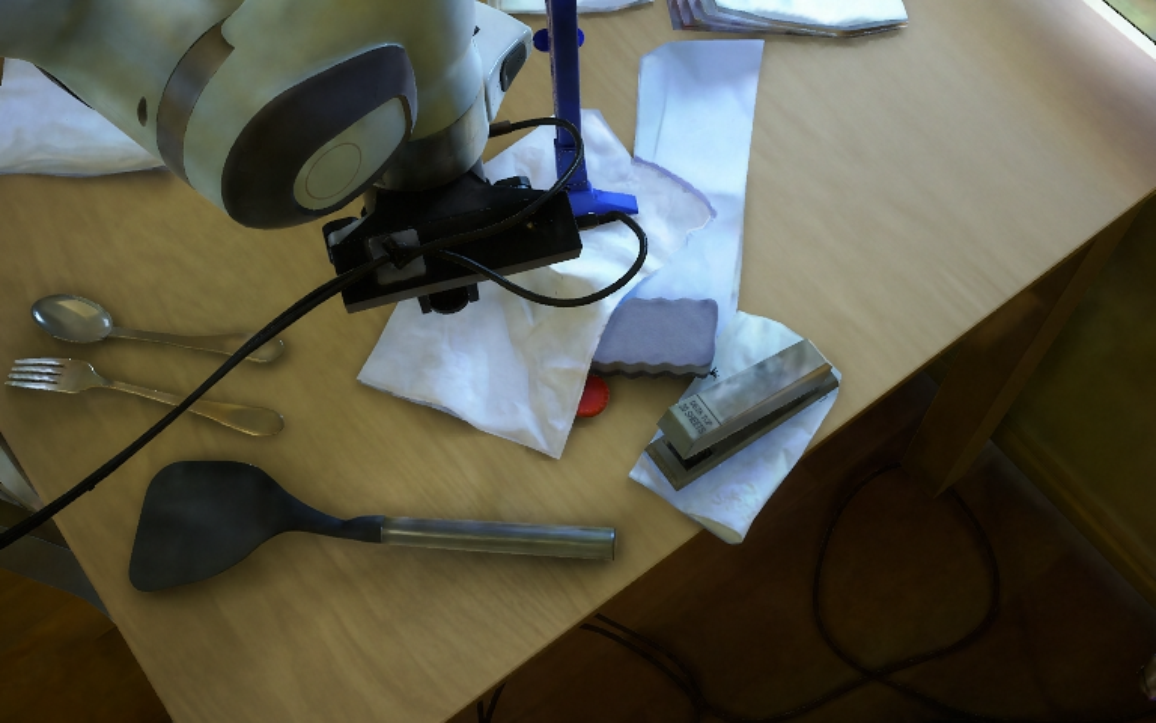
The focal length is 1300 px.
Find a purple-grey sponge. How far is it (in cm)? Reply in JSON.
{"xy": [649, 335], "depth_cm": 94.6}
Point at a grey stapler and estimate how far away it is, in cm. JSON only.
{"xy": [745, 408], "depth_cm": 88.0}
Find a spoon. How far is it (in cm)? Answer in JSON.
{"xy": [82, 318], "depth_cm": 98.3}
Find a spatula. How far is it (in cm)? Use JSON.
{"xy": [196, 523], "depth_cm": 89.0}
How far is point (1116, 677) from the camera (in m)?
1.580
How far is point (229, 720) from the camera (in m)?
0.852
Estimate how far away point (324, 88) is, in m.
0.586
